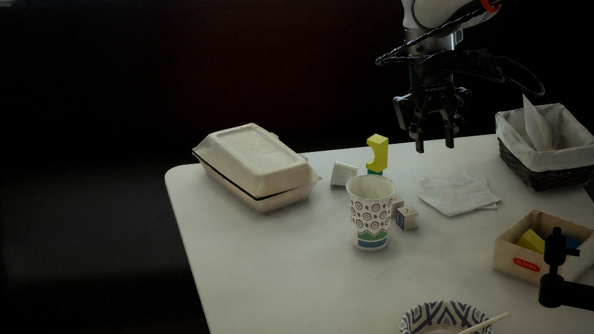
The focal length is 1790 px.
The scene depth at the white paper near (540, 142) is 11ft.
Taking depth into account, the patterned paper cup near (365, 203) and the white takeout container near (224, 156) are 1ft apart.
Measured in 3D, the distance from the white napkins near (470, 196) to pixel (112, 35) is 3ft.
